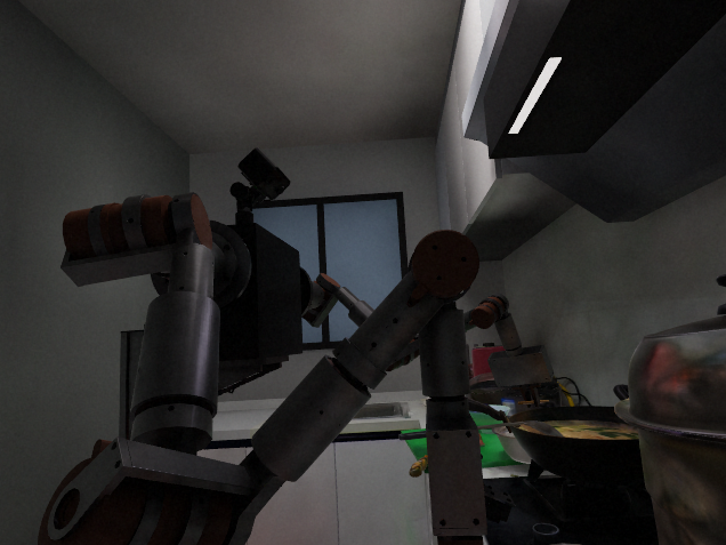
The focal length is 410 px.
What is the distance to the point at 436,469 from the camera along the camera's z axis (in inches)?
12.93

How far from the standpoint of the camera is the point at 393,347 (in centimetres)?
36.2

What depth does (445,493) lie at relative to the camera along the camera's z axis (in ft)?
1.063

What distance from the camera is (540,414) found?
37.63 inches

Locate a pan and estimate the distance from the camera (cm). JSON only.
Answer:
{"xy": [624, 465], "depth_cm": 65.5}

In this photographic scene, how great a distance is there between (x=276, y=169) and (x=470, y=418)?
0.776 metres

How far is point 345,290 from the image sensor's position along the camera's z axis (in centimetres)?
133.2

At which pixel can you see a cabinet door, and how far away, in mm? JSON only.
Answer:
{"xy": [364, 480], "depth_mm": 1786}

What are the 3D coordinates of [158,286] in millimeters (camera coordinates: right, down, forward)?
(-366, 27, 758)

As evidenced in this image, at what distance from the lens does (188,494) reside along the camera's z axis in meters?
0.318

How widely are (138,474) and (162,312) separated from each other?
183 mm

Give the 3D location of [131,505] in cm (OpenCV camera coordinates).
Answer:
(-15.6, 15.9, 28.0)

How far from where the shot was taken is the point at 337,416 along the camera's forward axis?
0.351 meters

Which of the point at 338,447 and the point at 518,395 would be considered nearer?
the point at 518,395

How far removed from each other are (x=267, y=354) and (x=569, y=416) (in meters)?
0.725

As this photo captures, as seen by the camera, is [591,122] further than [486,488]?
Yes

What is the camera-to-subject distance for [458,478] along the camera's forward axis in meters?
0.324

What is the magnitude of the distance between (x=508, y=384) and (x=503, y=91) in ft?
2.311

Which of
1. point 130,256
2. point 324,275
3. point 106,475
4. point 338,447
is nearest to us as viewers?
point 106,475
